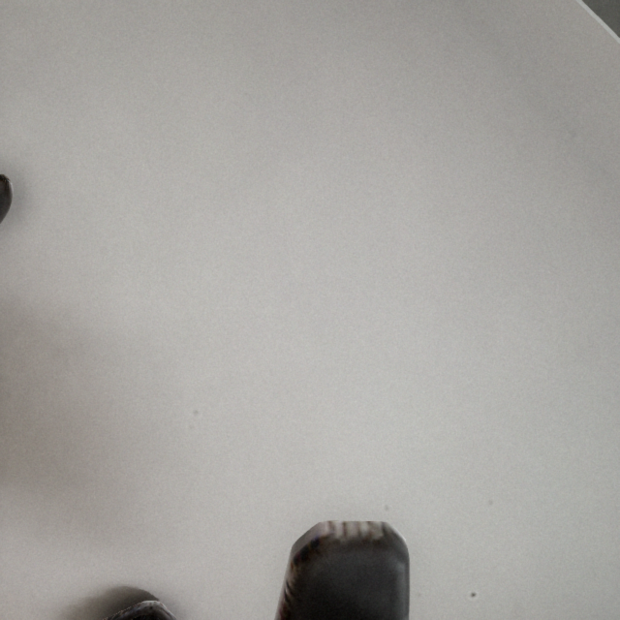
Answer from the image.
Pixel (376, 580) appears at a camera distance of 9 cm.
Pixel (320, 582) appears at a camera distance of 9 cm.
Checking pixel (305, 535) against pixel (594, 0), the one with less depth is pixel (305, 535).
